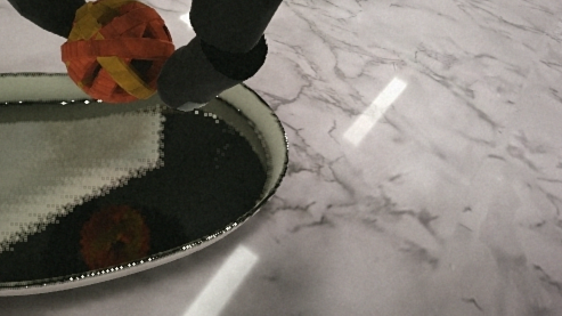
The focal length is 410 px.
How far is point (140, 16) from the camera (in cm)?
14.5
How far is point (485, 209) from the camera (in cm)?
25.5
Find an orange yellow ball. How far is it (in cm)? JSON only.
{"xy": [110, 64], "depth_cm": 14.0}
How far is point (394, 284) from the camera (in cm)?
20.4
